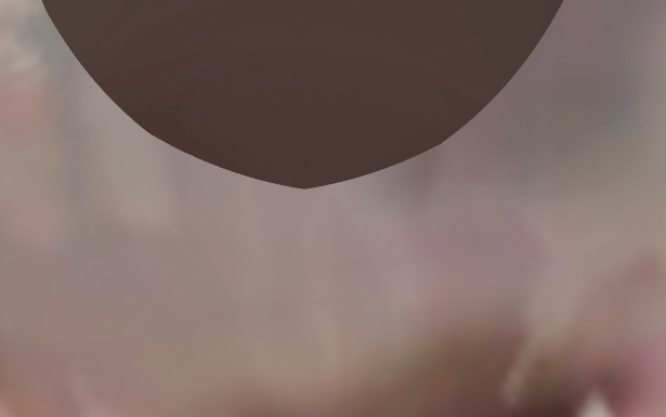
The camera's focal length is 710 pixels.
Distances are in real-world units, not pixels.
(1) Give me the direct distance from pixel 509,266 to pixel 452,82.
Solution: 88 mm
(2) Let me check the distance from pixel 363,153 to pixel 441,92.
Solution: 19 mm
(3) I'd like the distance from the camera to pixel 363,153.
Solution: 119 mm
